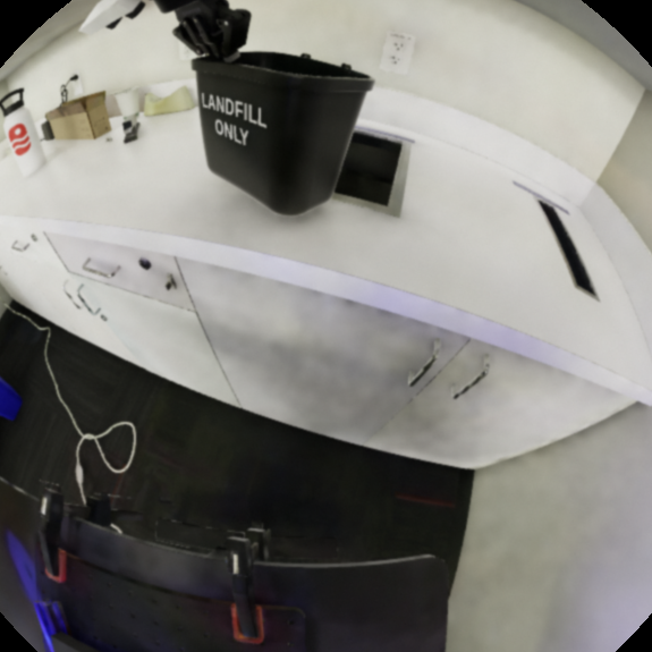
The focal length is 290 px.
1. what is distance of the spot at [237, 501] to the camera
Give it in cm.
85.5
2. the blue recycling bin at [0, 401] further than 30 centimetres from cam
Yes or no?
Yes.
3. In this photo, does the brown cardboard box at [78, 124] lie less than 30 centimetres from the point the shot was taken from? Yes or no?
No.
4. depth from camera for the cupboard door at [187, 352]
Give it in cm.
66.9
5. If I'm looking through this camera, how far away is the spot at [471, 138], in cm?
58.4
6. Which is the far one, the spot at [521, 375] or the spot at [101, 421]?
spot at [101, 421]
